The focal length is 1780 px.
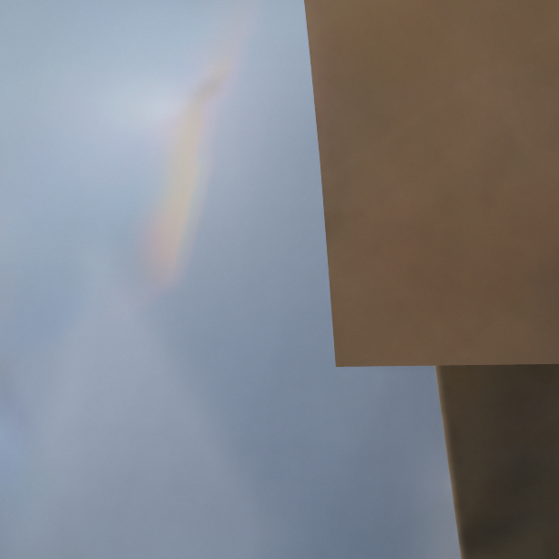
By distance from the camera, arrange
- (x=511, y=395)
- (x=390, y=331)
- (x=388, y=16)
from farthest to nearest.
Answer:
(x=511, y=395) → (x=390, y=331) → (x=388, y=16)

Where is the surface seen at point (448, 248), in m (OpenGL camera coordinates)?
(0.060, 0.011, -0.636)

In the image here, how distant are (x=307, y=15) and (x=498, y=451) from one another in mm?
410

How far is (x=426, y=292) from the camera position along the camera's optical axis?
644 mm

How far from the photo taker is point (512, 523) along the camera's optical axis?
3.351 feet

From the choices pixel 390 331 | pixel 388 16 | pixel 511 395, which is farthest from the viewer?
pixel 511 395

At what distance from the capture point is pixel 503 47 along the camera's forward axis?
0.606 meters

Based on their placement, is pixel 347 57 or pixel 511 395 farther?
pixel 511 395

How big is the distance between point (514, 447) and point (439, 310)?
329mm

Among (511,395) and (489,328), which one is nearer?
(489,328)

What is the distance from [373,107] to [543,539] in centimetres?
47.7

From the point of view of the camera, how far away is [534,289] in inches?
25.09

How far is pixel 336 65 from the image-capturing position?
61.7 centimetres

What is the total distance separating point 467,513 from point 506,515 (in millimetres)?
22

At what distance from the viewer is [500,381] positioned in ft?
2.987

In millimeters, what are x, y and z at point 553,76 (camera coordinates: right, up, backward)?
(94, 69, -608)

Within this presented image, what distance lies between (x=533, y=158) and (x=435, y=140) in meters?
0.034

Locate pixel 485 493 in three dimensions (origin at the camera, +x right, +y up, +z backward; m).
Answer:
(0.116, -0.120, -0.998)

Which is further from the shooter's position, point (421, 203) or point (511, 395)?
point (511, 395)

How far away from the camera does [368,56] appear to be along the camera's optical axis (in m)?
0.614

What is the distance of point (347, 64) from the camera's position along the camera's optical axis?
61.6 cm

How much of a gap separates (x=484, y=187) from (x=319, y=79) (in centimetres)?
6.9

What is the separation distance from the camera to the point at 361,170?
0.630m
